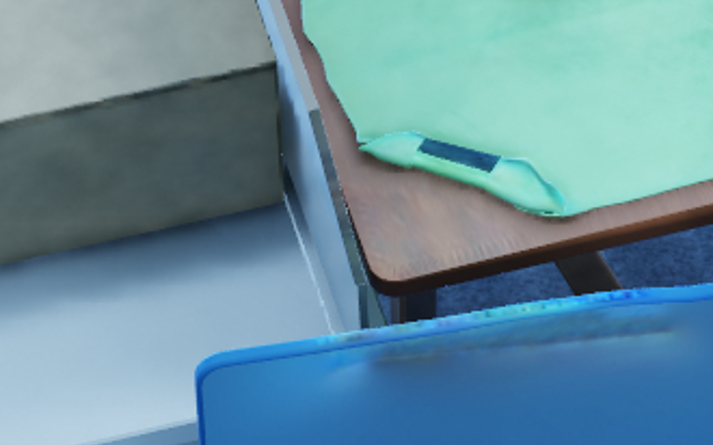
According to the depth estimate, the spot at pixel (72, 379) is 340 cm from the camera.
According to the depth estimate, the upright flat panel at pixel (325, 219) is 338 cm from the camera.
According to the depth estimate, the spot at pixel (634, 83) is 339 cm from the camera.
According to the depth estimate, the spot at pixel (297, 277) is 345 cm from the camera.
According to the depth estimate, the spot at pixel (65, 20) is 340 cm from the camera.
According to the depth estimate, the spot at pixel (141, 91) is 337 cm from the camera.
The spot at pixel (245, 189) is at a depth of 346 cm.
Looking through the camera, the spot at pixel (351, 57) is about 341 cm away.
